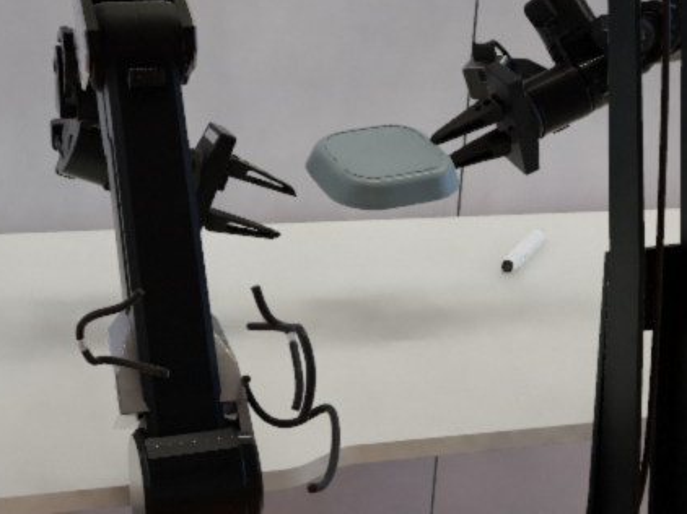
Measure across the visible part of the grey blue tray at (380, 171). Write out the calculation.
Actual size: about 12.7 cm
Edge pixels: (312, 178), (447, 156)
Size in pixels = sqrt((447 - 312)^2 + (178 - 156)^2) = 137 px
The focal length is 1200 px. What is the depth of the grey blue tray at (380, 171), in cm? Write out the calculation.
Depth = focal length * actual size / size in pixels = 1200 * 12.7 / 137 = 111.2 cm
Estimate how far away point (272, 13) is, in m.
1.384
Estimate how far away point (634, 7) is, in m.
0.772
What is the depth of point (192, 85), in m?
1.378
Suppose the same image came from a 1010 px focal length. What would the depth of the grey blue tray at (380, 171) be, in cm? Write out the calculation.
Depth = focal length * actual size / size in pixels = 1010 * 12.7 / 137 = 93.6 cm
